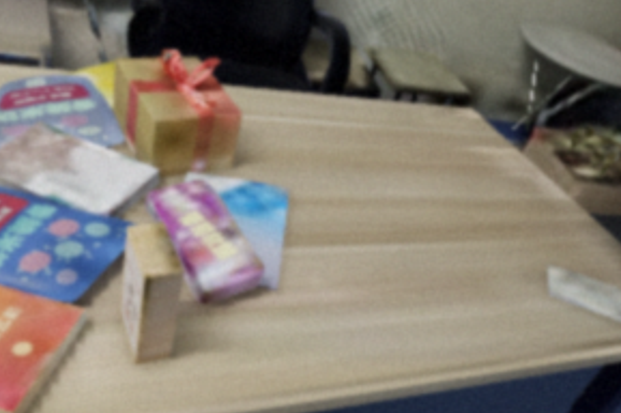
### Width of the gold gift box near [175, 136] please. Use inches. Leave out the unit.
9.1

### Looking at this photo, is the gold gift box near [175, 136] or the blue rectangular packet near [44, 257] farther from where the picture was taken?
gold gift box

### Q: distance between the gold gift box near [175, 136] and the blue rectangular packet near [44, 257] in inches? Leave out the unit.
11.7

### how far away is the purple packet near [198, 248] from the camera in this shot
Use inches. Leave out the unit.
35.3

